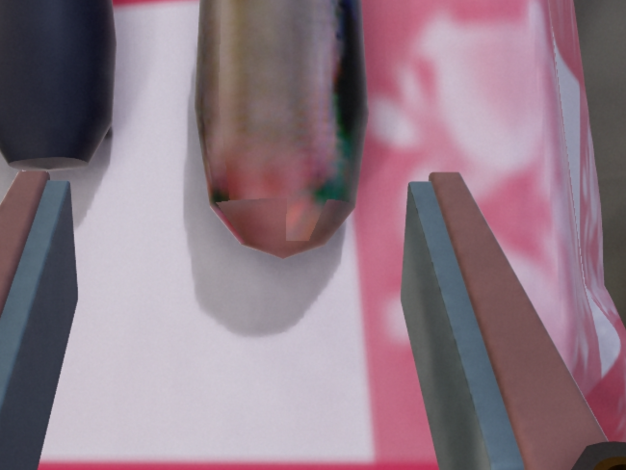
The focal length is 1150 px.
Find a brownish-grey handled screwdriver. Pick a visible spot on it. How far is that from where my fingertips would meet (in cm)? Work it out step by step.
Where the fingertips would meet: at (239, 233), depth ~ 16.4 cm
Brownish-grey handled screwdriver: at (263, 23), depth ~ 21.8 cm
Ahead = object depth - fingertip depth = 21.8 - 16.4 = 5.4 cm
Right of the fingertips ~ 0.4 cm
Down from the fingertips ~ -3.6 cm
Total distance = sqrt(ahead**2 + right**2 + down**2) = sqrt(5.4**2 + 0.4**2 + (-3.6)**2) = 6.5 cm
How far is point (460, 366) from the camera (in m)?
0.120
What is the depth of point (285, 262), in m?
0.246
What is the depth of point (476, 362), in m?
0.119
